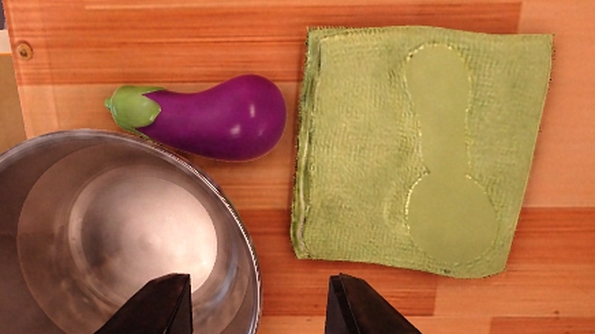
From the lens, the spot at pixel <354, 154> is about 16.1 cm away.
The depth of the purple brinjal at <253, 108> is 14.4 cm.
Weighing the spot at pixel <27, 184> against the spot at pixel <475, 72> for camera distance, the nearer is the spot at pixel <27, 184>.
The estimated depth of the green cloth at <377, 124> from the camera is 16.0 cm.
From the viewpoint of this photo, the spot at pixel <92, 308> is 16.8 cm away.
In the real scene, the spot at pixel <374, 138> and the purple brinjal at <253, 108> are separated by 5.5 cm, point to point.
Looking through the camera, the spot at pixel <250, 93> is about 14.5 cm away.
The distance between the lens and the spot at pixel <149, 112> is 14.7 cm.
